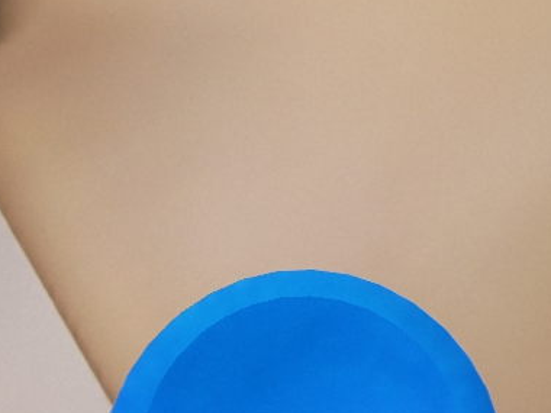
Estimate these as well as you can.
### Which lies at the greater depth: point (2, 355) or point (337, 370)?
Point (2, 355).

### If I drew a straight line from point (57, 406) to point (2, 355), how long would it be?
1.2cm.

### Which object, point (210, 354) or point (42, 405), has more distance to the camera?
Point (42, 405).

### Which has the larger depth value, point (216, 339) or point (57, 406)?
Point (57, 406).

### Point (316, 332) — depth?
5.7cm.

